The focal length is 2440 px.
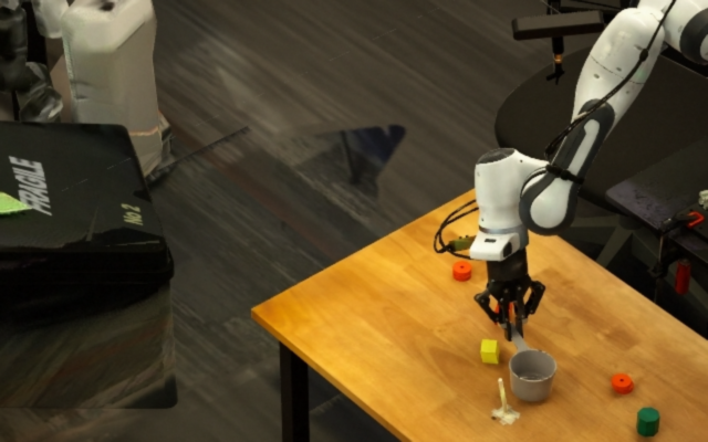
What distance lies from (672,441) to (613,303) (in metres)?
0.383

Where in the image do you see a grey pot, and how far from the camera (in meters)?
(540, 370), 4.461 meters

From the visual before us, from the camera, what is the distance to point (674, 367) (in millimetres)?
4498

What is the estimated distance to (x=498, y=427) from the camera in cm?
437.7

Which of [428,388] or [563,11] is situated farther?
[563,11]

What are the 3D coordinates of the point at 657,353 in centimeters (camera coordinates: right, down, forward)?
(56.4, 24.5, 452.9)

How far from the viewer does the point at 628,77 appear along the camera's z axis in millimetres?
4136

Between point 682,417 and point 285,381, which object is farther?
point 285,381

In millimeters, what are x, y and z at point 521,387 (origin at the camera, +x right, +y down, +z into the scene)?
(302, 300, 4396)

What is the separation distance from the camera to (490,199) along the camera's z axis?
4.356 meters

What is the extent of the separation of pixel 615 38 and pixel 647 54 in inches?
4.34

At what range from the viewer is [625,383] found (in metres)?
4.433

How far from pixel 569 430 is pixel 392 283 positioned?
0.513 metres

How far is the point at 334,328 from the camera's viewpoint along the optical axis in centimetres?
458.5

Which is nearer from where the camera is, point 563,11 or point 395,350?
point 395,350

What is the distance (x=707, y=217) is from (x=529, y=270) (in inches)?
14.26

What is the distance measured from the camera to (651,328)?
4582mm

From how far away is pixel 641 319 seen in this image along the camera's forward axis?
460.1 cm
